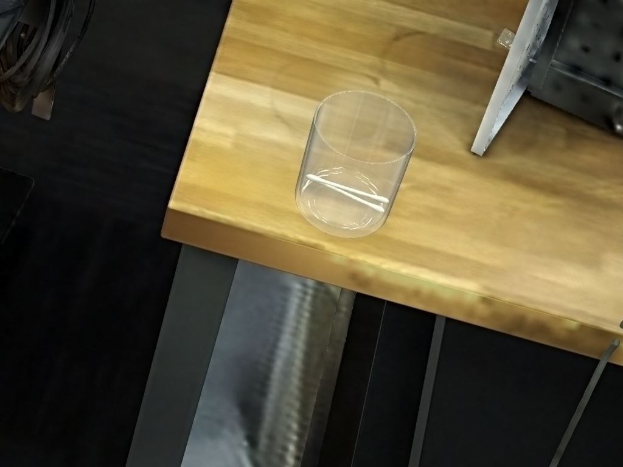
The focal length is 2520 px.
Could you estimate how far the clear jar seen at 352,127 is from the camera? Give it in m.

2.16 metres.

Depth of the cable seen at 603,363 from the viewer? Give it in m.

2.16 metres.

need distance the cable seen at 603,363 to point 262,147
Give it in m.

0.35 metres.

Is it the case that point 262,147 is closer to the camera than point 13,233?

Yes.

